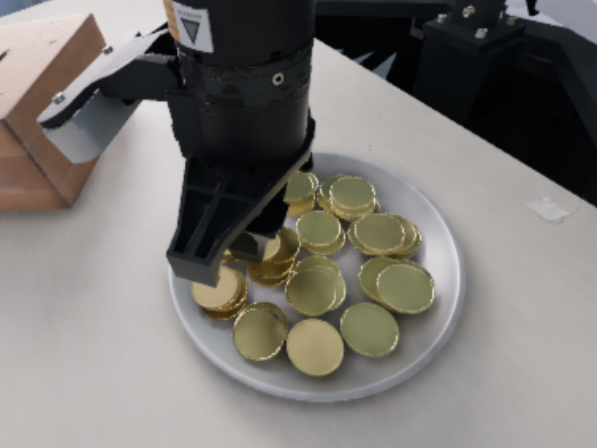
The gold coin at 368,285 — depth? 24.4 cm.
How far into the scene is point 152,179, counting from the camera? 32.4 cm.
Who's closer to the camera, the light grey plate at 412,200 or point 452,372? Point 452,372.
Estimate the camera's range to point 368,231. 26.5 cm.
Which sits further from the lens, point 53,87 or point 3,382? Point 53,87.
